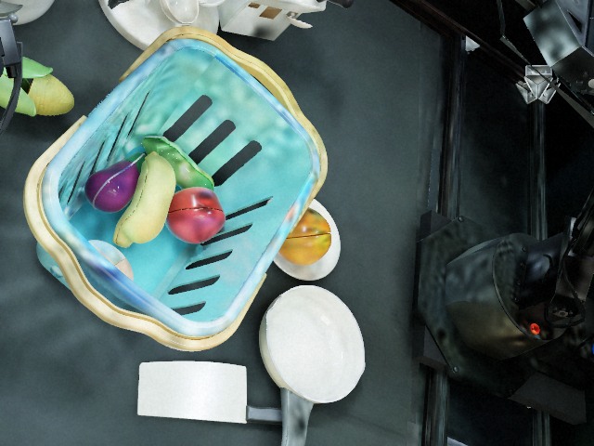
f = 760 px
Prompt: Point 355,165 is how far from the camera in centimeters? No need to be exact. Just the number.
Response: 91

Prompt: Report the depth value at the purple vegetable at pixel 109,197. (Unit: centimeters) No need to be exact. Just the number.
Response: 67

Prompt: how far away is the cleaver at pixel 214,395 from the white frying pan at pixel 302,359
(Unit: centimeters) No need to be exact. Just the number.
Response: 11

